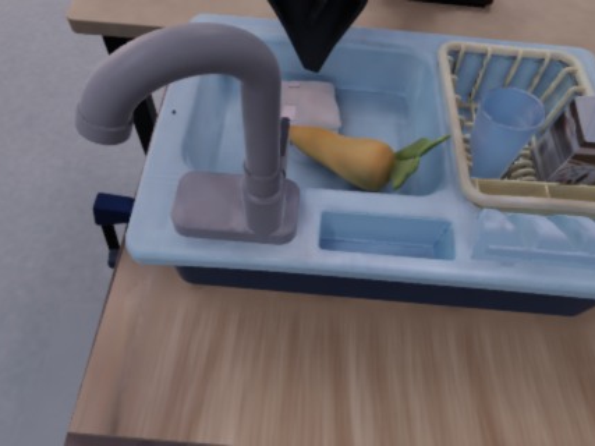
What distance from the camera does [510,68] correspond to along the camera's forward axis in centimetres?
43.6

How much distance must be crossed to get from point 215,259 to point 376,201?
124 millimetres

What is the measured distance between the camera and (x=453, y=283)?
30.5 centimetres

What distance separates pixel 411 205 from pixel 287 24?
0.154 m

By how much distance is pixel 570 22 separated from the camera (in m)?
0.652

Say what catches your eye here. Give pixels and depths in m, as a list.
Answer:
- orange carrot (374, 163): 0.364 m
- blue cup (493, 126): 0.321 m
- yellow dish rack (521, 201): 0.324 m
- grey toy faucet spout (119, 101): 0.165 m

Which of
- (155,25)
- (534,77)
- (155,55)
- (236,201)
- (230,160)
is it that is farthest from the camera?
(155,25)

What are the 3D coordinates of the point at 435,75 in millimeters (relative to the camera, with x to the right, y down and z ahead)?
(126, -135, 407)

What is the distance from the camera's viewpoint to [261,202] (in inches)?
10.22

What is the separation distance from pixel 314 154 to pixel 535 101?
0.583 ft

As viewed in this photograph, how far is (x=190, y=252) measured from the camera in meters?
0.297

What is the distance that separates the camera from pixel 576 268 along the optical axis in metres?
0.306

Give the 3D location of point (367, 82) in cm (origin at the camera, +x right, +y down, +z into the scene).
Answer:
(7.2, -14.5, 46.0)

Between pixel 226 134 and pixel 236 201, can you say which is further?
pixel 226 134

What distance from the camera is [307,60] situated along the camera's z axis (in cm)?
33.1

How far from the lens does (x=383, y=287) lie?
34.4cm

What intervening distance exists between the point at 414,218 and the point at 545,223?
0.280 ft

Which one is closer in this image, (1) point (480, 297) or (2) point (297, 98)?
(1) point (480, 297)
